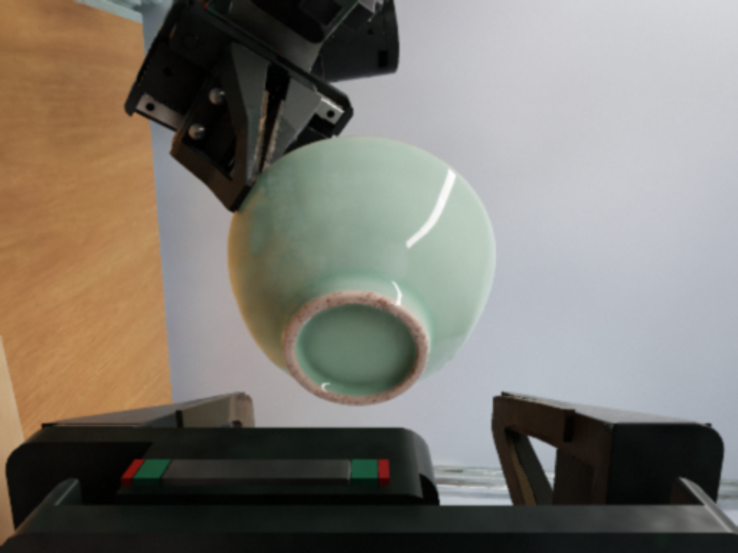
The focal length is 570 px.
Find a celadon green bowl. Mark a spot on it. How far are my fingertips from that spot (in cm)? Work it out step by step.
Where the fingertips would meet: at (373, 413), depth: about 17.8 cm
Celadon green bowl: at (399, 295), depth: about 19.5 cm
Forward = object depth - fingertip depth = 19.5 - 17.8 = 1.7 cm
Right of the fingertips: about 0.9 cm
Down from the fingertips: about -3.6 cm
Total distance = sqrt(forward^2 + right^2 + down^2) = sqrt(1.7^2 + 0.9^2 + (-3.6)^2) = 4.1 cm
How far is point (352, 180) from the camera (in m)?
0.205
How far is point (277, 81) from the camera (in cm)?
27.5
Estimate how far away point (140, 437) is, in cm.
9.5
